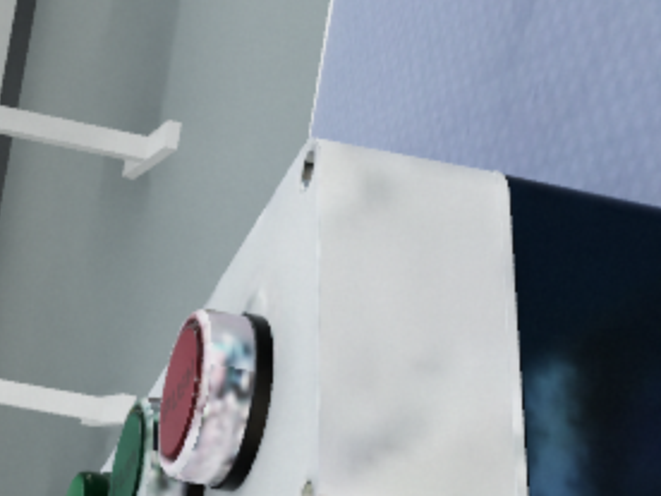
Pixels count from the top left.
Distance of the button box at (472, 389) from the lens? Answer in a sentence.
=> It's roughly 259 mm from the lens.
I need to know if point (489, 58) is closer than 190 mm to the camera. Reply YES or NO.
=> NO
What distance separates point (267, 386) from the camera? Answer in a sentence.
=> It's 271 mm away.
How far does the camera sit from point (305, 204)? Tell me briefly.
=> About 274 mm from the camera.
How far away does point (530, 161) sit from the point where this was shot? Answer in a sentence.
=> The camera is 365 mm from point (530, 161).
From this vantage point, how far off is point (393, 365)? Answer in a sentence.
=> It's 256 mm away.
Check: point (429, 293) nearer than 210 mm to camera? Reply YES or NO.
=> NO
